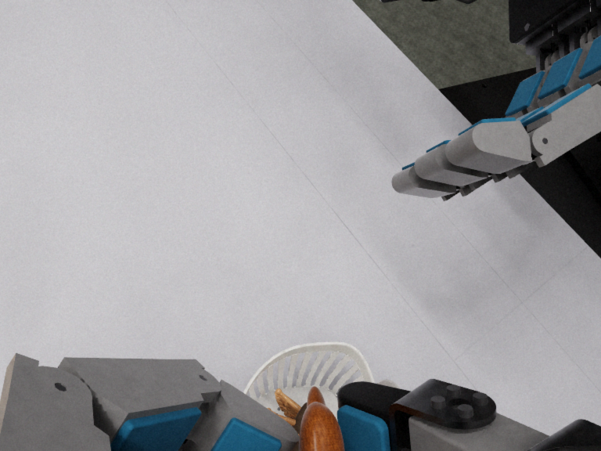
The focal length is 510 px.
<question>I need the actual distance from the white slatted plastic basket near <302, 392> to the surface at <198, 351>, not the on-screen one. I need it in inches.</question>
<answer>roughly 3.3 inches</answer>
<question>Is it more than 30 inches from the camera to the white slatted plastic basket near <302, 392>? Write 1 for yes and 0 for no.</question>
<answer>0</answer>
<question>Tell me which of the surface at <242, 50> and the surface at <436, 333> sits nearer to the lens.</question>
<answer>the surface at <436, 333></answer>
<question>What is the Euclidean distance between the surface at <527, 55> and the surface at <436, 333>? I need it in inches.</question>
<answer>roughly 54.9 inches</answer>
<question>Estimate the camera's range to the surface at <111, 336>. I need it in inches.</question>
<answer>roughly 14.8 inches</answer>
<question>Compute the depth of the surface at <198, 351> in camera coordinates. I need it in inches.</question>
<answer>roughly 15.1 inches</answer>
<question>For the surface at <527, 55> and the surface at <350, 272>, which is farther from the camera?</question>
<answer>the surface at <527, 55></answer>
